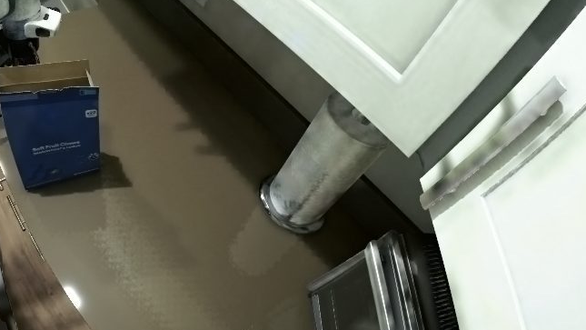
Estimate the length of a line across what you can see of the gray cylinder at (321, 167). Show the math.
Physical span: about 12.7 cm
Edges: (297, 145), (346, 190)
Span in the image = sqrt((346 - 297)^2 + (190 - 145)^2) = 67 px
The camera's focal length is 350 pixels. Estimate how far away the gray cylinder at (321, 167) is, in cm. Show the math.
Distance from the camera = focal length * physical span / span in the image = 350 * 12.7 / 67 = 66.3 cm
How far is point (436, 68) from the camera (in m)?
0.28
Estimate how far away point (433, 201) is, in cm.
27.6
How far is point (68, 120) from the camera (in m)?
0.49
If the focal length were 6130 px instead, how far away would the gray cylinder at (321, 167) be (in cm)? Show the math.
Distance from the camera = focal length * physical span / span in the image = 6130 * 12.7 / 67 = 1162.0 cm
